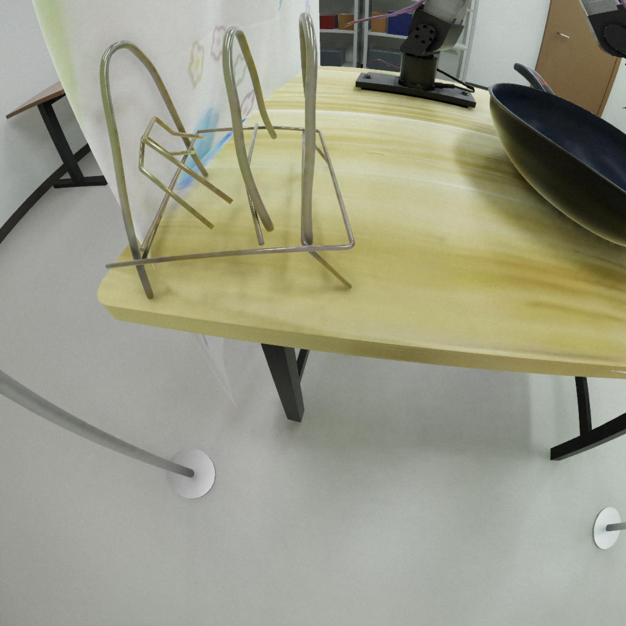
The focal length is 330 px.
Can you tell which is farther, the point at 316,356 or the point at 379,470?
the point at 316,356

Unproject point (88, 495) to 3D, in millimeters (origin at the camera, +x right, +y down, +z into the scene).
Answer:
(-702, 572, 736)

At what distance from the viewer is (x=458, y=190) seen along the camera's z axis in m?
0.285

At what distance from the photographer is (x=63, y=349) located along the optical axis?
1.033 metres

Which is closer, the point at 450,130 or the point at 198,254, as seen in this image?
the point at 198,254

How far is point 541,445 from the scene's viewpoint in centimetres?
79.5

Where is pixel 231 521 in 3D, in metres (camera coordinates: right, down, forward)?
(-0.219, 0.559, 0.729)

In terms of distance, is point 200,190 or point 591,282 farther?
point 200,190

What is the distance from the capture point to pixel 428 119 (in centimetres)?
39.0

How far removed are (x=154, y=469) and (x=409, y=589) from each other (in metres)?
0.791

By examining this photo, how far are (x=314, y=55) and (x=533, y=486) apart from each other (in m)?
1.108

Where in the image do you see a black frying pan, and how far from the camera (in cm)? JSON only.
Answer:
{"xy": [550, 132], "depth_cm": 34.4}

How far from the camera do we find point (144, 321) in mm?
226

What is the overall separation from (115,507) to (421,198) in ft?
3.516

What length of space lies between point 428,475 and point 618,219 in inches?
31.70

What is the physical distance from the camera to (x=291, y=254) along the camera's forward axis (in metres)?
0.237

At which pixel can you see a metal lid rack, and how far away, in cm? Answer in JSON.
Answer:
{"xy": [308, 148], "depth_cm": 15.8}

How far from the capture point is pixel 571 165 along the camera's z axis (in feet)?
0.625

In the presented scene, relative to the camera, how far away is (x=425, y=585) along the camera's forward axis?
60.7 centimetres
